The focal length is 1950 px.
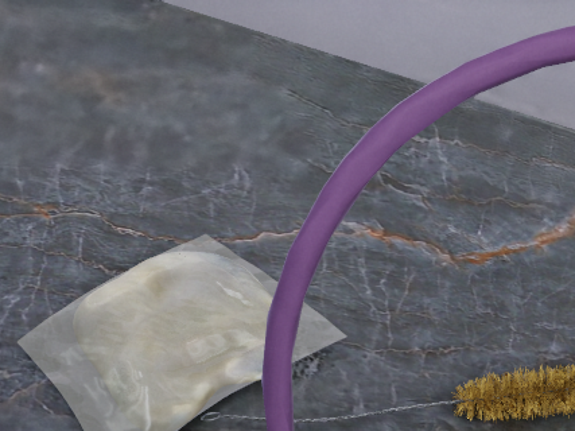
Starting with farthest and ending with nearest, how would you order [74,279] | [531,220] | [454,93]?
[531,220] > [74,279] > [454,93]

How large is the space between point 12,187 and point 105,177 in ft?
0.151

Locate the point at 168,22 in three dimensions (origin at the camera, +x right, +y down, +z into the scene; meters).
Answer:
(-0.063, -0.103, 1.045)

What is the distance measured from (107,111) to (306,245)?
2.089 feet

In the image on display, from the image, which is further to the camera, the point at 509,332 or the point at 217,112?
the point at 217,112

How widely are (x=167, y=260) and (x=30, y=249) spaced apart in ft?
0.223

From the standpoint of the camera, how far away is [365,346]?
91.1 centimetres

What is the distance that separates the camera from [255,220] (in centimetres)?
95.6

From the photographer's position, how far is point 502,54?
1.183 ft

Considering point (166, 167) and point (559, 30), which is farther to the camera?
point (166, 167)

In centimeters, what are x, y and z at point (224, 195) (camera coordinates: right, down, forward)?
(-3.1, -1.0, 96.5)

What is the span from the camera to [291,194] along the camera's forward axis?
971 millimetres

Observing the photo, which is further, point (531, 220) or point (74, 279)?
point (531, 220)

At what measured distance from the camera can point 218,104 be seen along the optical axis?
1.007m

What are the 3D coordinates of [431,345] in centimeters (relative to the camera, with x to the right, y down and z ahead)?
(6.8, 6.1, 91.7)

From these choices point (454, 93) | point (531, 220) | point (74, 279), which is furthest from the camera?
point (531, 220)

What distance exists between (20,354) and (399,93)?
264 mm

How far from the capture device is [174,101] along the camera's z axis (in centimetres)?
100.5

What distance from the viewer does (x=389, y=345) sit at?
0.913 meters

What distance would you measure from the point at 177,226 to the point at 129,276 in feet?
0.181

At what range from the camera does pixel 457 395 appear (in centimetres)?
89.8

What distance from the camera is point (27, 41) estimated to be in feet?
3.352

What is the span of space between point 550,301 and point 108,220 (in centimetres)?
21.7
